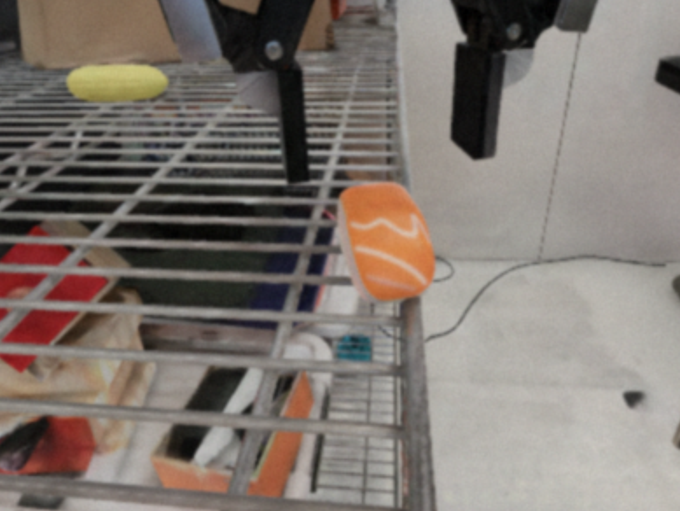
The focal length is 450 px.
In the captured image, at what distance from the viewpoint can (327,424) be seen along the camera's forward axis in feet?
0.45

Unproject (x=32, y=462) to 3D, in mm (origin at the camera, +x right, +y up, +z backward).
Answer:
(-348, -219, -579)

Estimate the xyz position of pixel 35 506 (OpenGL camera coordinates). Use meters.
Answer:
(-0.326, -0.253, -0.560)

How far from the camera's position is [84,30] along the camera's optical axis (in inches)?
18.82

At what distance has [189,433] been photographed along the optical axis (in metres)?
0.56

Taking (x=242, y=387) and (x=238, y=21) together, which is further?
(x=242, y=387)

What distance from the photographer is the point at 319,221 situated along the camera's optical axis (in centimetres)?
21.6

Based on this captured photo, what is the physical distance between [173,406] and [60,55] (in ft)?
1.53

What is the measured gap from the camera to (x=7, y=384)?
1.796ft

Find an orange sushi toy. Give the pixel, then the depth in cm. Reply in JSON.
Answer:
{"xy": [380, 237], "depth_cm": 16.1}

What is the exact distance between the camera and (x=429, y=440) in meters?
0.13

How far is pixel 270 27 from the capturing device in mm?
110

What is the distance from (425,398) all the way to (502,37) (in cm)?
10.8

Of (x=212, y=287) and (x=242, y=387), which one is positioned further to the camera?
(x=212, y=287)

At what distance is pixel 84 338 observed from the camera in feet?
1.82

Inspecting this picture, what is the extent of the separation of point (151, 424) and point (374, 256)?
576 millimetres

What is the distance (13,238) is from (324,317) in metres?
0.16
